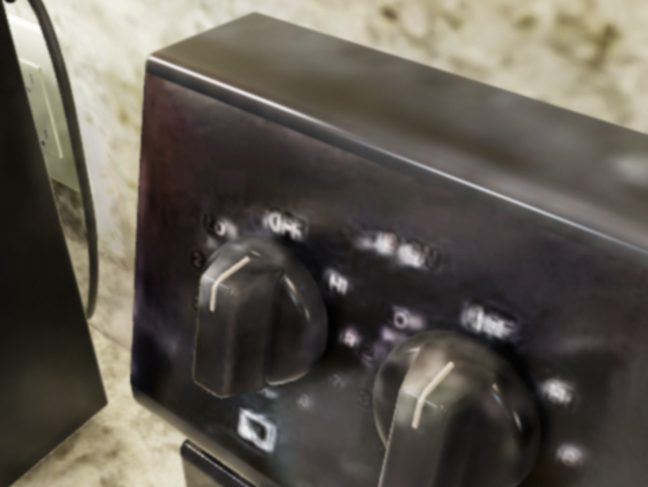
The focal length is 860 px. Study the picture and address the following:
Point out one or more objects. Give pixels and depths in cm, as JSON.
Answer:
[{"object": "range knob", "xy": [248, 337], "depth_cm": 27.1}]

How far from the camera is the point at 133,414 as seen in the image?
1.996 feet

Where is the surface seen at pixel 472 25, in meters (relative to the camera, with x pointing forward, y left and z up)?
(0.312, -0.053, 0.079)

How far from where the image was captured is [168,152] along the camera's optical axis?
29.7cm

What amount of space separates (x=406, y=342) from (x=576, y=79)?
0.12m

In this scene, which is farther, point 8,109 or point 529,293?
point 8,109

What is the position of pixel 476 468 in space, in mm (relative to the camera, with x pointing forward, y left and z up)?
(244, -42, -63)

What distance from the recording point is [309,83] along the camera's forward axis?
27.5 cm

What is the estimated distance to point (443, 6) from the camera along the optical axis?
31.5 centimetres

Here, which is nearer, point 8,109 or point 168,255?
point 168,255

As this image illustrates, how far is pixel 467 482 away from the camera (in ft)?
0.81

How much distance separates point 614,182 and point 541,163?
19 mm

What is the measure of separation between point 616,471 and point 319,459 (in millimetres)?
104

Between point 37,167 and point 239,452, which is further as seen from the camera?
point 37,167

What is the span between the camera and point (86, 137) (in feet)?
1.73

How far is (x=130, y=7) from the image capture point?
0.43 m

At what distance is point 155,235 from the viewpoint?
315mm

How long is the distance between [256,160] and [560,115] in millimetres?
94
